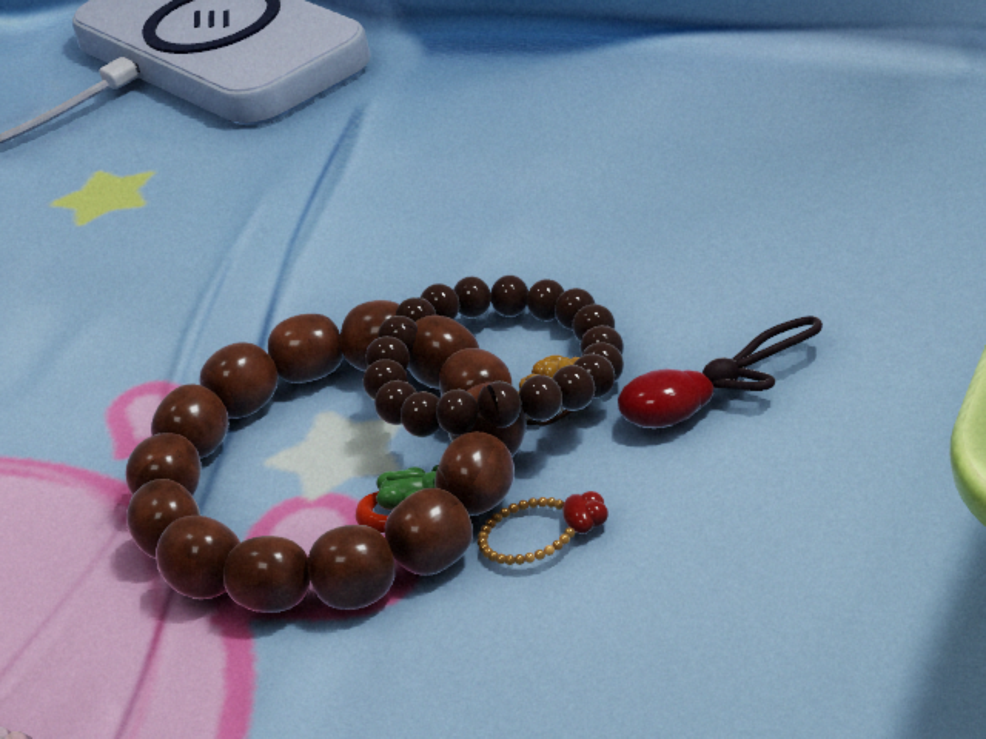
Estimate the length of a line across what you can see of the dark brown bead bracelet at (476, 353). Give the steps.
Real size ~ 5.9 cm
Edge pixels: (365, 372), (615, 330)
Apparent size = sqrt((615 - 365)**2 + (372 - 330)**2) = 254 px
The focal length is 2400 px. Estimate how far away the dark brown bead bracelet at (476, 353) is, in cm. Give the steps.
Distance from the camera = focal length * real size / apparent size = 2400 * 5.9 / 254 = 55.7 cm
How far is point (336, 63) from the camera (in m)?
0.70
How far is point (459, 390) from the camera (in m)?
0.52
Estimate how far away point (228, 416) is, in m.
0.57
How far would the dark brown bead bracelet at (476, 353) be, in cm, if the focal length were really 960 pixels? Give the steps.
Distance from the camera = focal length * real size / apparent size = 960 * 5.9 / 254 = 22.3 cm
